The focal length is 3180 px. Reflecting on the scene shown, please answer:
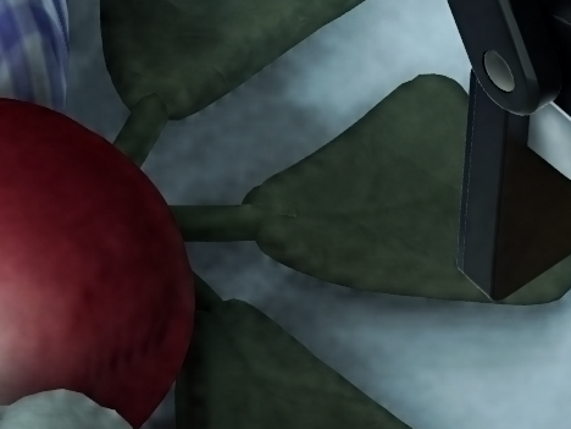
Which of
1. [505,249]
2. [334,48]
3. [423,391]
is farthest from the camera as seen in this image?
[334,48]

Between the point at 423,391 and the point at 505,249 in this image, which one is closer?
the point at 505,249

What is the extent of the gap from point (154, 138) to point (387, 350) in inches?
2.58

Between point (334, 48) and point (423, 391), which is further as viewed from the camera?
point (334, 48)

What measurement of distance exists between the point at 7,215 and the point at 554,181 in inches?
8.62

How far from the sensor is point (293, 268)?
64.9 cm

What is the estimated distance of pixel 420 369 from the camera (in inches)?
25.85

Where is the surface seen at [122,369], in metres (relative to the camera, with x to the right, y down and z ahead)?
(-0.030, 0.029, 0.588)

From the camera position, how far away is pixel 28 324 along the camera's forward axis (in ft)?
1.890

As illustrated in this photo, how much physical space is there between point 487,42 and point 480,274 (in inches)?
1.69

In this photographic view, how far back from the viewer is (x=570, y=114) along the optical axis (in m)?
0.354

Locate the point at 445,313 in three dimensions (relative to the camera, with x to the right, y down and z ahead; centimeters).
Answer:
(3.4, 2.1, 66.5)

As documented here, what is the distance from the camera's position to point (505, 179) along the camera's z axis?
36.8cm

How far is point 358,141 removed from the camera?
670mm

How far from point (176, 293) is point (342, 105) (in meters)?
0.110

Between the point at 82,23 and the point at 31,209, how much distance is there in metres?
0.135

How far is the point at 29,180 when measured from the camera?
0.584m

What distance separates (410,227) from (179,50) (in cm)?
6.0

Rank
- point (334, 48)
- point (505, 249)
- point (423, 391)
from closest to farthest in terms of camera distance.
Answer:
1. point (505, 249)
2. point (423, 391)
3. point (334, 48)

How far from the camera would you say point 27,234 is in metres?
0.578

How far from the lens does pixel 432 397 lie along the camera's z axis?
65.3 cm

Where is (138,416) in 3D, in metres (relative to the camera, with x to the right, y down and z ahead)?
(-0.028, 0.038, 0.598)
